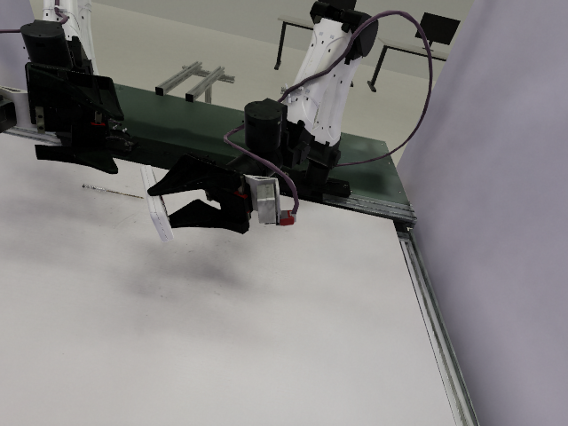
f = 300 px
Comparing how far the spot at (x=229, y=265) and the spot at (x=563, y=370) are from the camera, the farther is the spot at (x=229, y=265).
From the look of it, the white remote control at (x=156, y=205) is 383mm from the camera.
Looking at the spot at (x=98, y=303) and the spot at (x=4, y=365), the camera sits closer to the spot at (x=4, y=365).
The camera's distance to the spot at (x=17, y=116) comes out to 450mm.
The depth at the spot at (x=430, y=345) is 529mm.
The spot at (x=394, y=350) is at a depth of 508mm.
The estimated distance from the spot at (x=563, y=370) to the white remote control at (x=156, y=205) is 548mm.
In the real scene, the spot at (x=98, y=303) and the spot at (x=4, y=365) are separated by 123mm, point to point.
